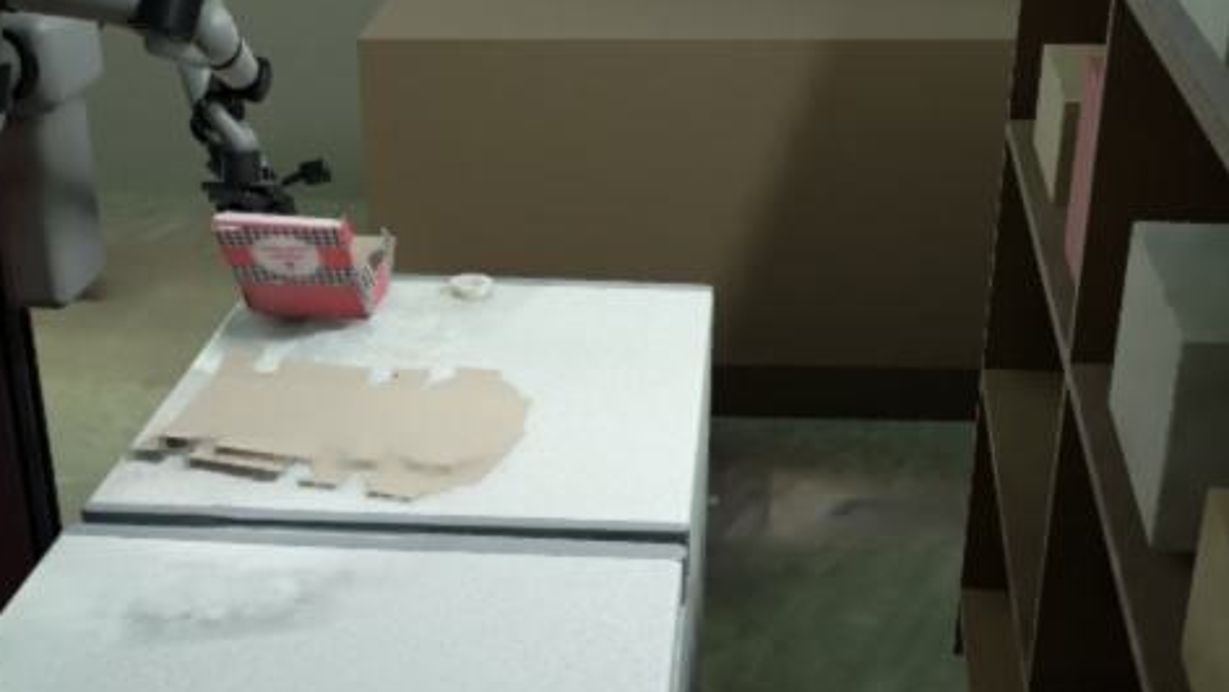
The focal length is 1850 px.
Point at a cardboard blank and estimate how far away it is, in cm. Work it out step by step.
Location: (313, 396)
Opposite edges: (192, 398), (523, 423)
Size in the image = sqrt((523 - 192)^2 + (423 - 398)^2) = 332 px
Real size: about 43.8 cm
Distance from the camera = focal length * real size / size in the image = 1850 * 43.8 / 332 = 244.1 cm
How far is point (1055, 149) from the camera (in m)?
2.568
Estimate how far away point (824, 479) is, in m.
4.134
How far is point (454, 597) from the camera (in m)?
1.934
